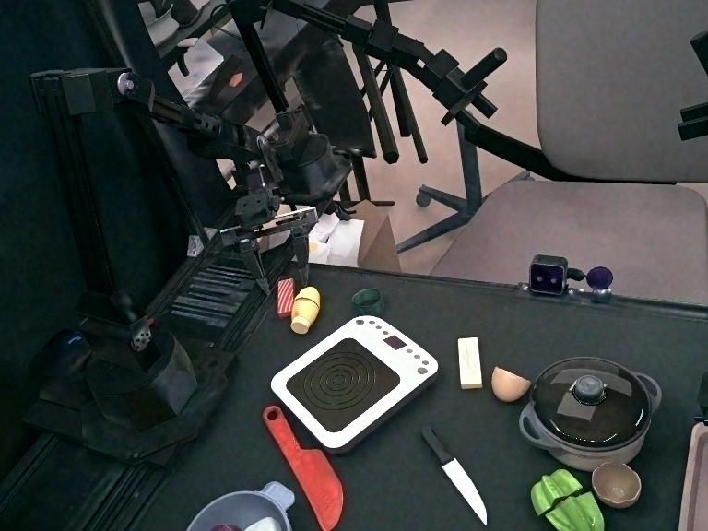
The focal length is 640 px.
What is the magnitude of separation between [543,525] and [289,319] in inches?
18.12

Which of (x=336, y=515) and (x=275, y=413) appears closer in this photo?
(x=336, y=515)

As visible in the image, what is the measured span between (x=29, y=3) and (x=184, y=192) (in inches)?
14.54

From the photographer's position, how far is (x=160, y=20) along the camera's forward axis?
1.387 meters

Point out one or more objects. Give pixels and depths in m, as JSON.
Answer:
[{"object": "green toy", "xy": [559, 499], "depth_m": 0.632}, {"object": "dark pot lid", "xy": [591, 418], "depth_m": 0.658}, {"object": "toy knife", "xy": [463, 482], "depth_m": 0.703}, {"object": "white toy stove", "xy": [333, 400], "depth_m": 0.791}]

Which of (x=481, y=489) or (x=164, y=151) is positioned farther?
(x=164, y=151)

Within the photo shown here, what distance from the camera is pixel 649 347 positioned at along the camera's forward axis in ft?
2.607

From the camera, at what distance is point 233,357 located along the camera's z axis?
892mm

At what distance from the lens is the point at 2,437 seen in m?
0.883

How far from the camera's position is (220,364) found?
88.3 centimetres

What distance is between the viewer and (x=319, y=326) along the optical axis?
3.091 feet

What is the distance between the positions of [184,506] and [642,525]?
0.499m

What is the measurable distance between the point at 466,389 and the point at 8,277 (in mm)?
638

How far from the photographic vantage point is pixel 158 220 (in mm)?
1081

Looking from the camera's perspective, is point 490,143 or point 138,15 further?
point 490,143

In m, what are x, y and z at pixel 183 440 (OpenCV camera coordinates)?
(-0.217, 0.222, 0.800)

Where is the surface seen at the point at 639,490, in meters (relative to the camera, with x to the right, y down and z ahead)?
(0.273, 0.217, 0.635)

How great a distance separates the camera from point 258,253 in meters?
1.012
